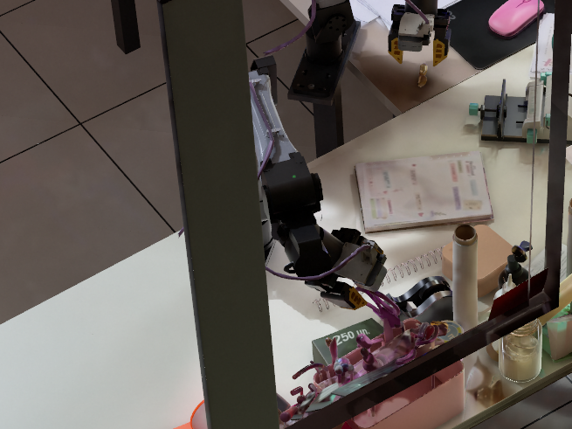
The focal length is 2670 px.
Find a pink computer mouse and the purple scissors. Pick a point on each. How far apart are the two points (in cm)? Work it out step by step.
Pink computer mouse: at (510, 12), depth ≈ 479.5 cm
Purple scissors: at (388, 327), depth ≈ 419.7 cm
Offset in the image plane ≈ 60.3 cm
Depth offset = 479.5 - 419.7 = 59.8 cm
Distance = sqrt(offset in the image plane^2 + depth offset^2) = sqrt(60.3^2 + 59.8^2) = 84.9 cm
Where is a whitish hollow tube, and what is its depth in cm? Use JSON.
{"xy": [461, 307], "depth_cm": 424.3}
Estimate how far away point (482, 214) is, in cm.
448.7
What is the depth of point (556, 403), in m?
5.167
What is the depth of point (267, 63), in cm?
409.4
